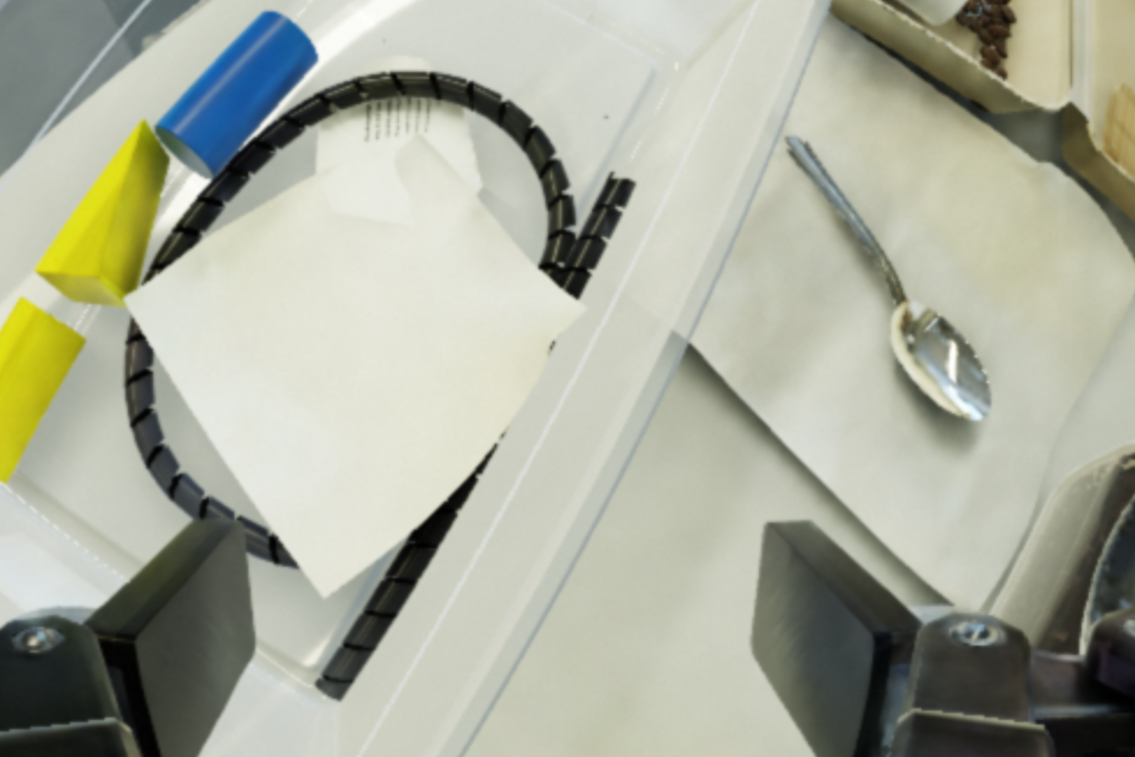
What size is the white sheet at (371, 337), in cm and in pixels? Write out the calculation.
Physical size: about 12.2 cm
Opposite edges: (218, 452), (508, 235)
Size in pixels = sqrt((508 - 218)^2 + (452 - 235)^2) = 362 px
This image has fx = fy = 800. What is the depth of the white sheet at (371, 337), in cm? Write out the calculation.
Distance from the camera = focal length * physical size / size in pixels = 800 * 12.2 / 362 = 27.0 cm
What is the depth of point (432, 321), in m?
0.266
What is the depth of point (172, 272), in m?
0.258
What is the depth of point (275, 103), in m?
0.274
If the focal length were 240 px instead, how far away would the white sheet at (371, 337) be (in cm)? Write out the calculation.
Distance from the camera = focal length * physical size / size in pixels = 240 * 12.2 / 362 = 8.1 cm
